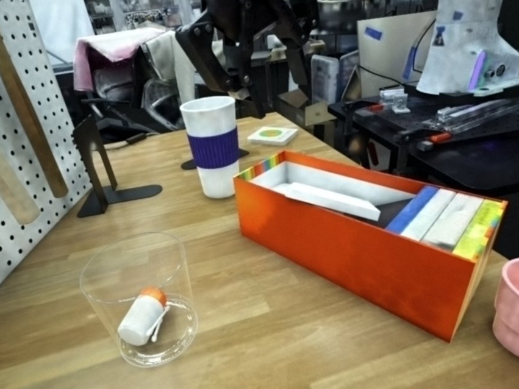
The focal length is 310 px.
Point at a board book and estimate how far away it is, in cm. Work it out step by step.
Location: (307, 193)
Edges: (286, 188), (379, 212)
Size in the image = sqrt((379 - 286)^2 + (212 - 188)^2) = 96 px
Physical size ≈ 9.5 cm
Depth = focal length * physical size / size in the image = 310 * 9.5 / 96 = 30.7 cm
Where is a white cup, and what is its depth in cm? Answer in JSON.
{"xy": [205, 114], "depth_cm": 46.7}
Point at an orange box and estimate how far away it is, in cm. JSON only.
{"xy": [438, 288], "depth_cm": 26.0}
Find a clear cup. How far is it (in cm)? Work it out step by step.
Location: (133, 260)
Edges: (116, 241), (184, 350)
Size in the image = sqrt((184 - 116)^2 + (350 - 241)^2) = 128 px
Physical size ≈ 12.4 cm
Depth = focal length * physical size / size in the image = 310 * 12.4 / 128 = 30.0 cm
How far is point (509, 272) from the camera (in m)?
0.27
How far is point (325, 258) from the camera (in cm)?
34.4
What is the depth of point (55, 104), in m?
0.57
